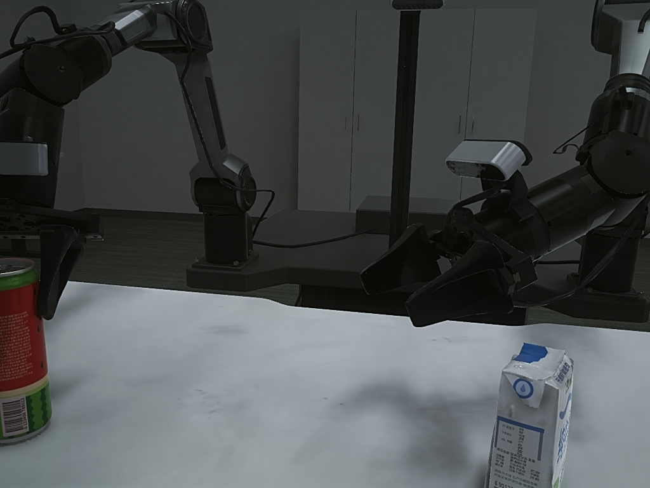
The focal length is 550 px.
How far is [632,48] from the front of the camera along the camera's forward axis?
54.7 centimetres

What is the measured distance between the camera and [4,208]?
46.0 centimetres

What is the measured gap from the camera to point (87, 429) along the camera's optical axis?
19.05 inches

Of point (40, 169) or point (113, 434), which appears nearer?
point (40, 169)

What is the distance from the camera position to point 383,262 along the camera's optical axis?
19.40 inches

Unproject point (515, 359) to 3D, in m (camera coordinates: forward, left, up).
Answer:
(0.392, -0.135, -0.082)

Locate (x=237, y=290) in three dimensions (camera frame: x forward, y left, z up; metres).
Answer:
(0.910, 0.144, -0.077)

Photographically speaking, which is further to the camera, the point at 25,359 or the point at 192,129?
the point at 192,129

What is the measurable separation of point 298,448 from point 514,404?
0.186 meters

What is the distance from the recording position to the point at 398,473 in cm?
43.4

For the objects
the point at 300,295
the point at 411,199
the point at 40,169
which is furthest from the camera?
the point at 411,199

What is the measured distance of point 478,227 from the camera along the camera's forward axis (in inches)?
17.40

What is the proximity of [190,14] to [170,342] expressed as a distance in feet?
1.362

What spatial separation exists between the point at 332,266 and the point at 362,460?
1.726 ft

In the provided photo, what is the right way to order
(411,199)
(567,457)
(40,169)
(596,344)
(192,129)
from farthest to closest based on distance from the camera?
1. (411,199)
2. (192,129)
3. (596,344)
4. (567,457)
5. (40,169)

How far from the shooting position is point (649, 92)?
522 millimetres

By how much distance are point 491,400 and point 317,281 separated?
0.447m

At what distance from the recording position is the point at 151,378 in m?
0.581

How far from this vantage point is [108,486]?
1.349 ft

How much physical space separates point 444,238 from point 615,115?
0.624 feet

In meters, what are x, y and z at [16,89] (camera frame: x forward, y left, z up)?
(0.506, 0.282, 0.141)

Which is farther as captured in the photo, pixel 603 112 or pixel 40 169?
pixel 603 112

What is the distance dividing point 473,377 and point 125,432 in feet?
1.165
